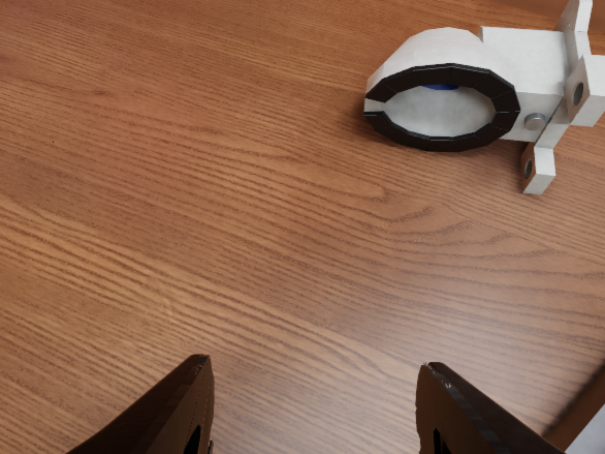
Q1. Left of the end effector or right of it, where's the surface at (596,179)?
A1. right

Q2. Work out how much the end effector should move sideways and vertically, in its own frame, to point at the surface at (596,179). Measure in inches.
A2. right 9.4 in and down 2.1 in

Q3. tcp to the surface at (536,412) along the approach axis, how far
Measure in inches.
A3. around 6.2 in

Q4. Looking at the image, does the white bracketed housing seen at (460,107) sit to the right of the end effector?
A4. yes

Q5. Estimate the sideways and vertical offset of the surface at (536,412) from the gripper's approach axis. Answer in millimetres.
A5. right 152 mm and down 170 mm

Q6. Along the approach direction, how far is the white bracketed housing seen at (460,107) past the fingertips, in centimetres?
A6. around 30.5 cm

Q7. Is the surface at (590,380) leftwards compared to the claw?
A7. no

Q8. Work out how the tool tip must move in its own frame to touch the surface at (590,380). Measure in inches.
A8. right 7.6 in, down 6.2 in and forward 6.9 in

